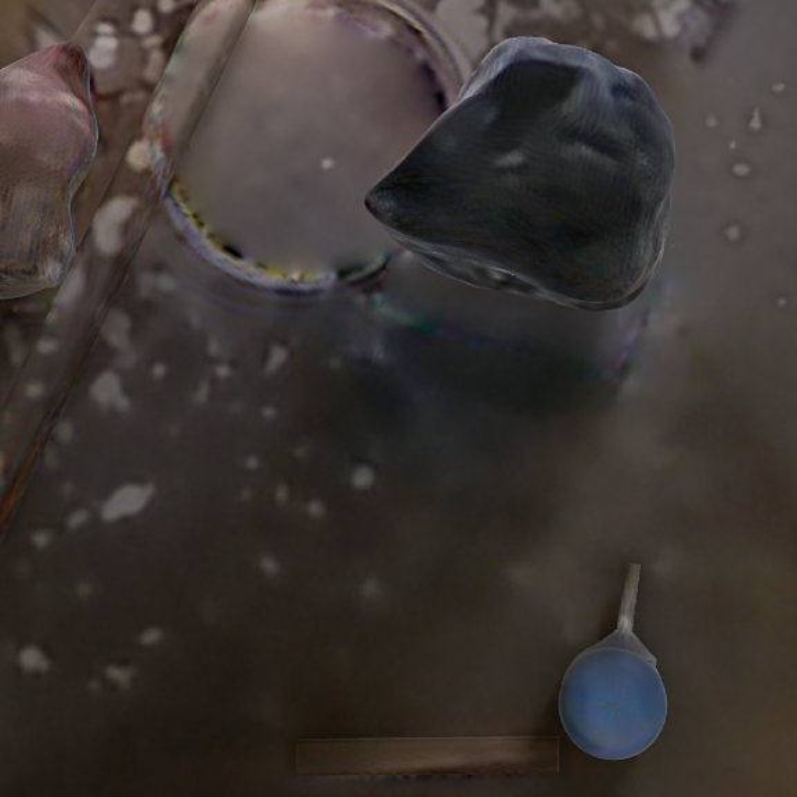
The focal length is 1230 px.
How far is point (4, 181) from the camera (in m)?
0.761
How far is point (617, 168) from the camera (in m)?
0.609
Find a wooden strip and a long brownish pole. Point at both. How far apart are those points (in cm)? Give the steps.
Wooden strip: pixel (332, 753), depth ≈ 78.2 cm
Long brownish pole: pixel (166, 150), depth ≈ 81.3 cm
Difference across the image ≈ 40.7 cm
Depth difference = 81.3 − 78.2 = 3.1 cm
Total distance = √(difference across the image² + depth difference²) = √(40.7² + 3.1²) = 40.8 cm
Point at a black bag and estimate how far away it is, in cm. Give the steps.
Position in the image: (496, 209)
Opposite edges: (418, 139), (670, 202)
Size in the image = √((670 − 418)² + (202 − 139)²) = 260 px
True size ≈ 13.6 cm
Depth = focal length × true size ÷ size in the image = 1230 × 13.6 ÷ 260 = 64.3 cm
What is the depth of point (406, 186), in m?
0.629
